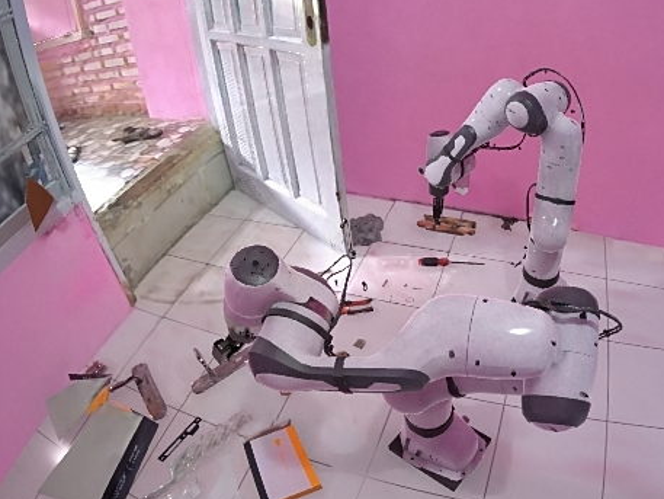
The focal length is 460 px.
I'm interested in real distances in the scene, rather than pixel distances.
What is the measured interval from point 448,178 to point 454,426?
2.373 feet

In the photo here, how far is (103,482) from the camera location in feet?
3.370

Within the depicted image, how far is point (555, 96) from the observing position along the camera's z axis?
3.274 ft

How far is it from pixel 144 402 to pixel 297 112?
1.048 meters

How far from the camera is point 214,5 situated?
5.144 ft

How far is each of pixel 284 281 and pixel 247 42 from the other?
119.2 centimetres

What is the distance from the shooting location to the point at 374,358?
0.570m

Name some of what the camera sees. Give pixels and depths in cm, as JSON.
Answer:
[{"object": "long clear plastic sleeve", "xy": [182, 464], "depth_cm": 113.0}]

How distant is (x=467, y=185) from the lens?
1485 mm

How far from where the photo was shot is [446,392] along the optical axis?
77.9cm

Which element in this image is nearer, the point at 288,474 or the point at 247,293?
the point at 247,293

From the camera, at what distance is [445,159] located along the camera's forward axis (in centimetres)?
129.6

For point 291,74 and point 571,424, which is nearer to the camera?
point 571,424

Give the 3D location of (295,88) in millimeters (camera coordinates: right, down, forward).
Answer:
(-130, -520, 1430)

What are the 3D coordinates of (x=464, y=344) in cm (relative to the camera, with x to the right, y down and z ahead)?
(15.9, 11.6, 53.3)

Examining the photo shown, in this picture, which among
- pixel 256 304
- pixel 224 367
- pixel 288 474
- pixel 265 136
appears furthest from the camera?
pixel 265 136

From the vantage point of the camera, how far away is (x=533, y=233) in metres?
1.123

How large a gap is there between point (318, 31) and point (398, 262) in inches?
33.42
